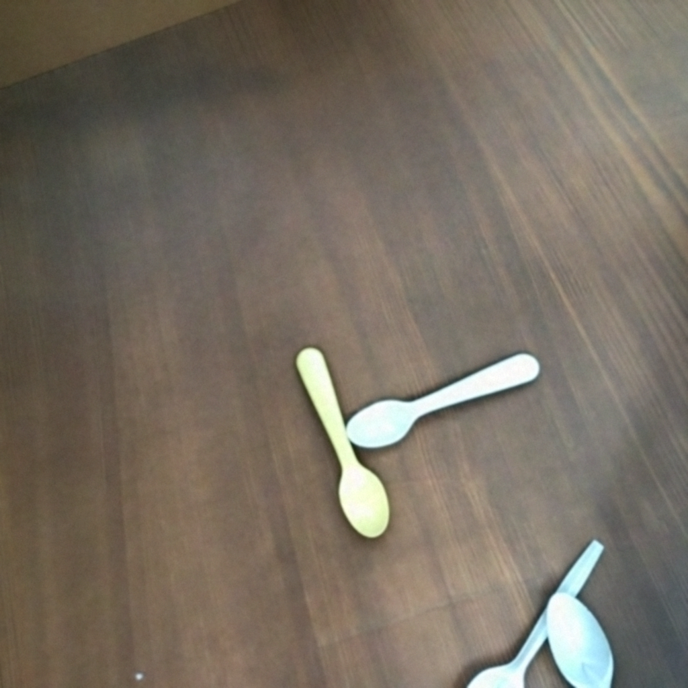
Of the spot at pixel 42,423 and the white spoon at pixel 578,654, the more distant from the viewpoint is the spot at pixel 42,423.
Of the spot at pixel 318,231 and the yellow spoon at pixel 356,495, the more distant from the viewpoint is the spot at pixel 318,231.
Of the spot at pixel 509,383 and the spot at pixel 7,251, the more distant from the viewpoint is the spot at pixel 7,251.
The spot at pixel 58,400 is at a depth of 52.4 cm.
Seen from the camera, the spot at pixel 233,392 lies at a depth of 50.9 cm.
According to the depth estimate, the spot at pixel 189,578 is 45.7 cm from the camera.
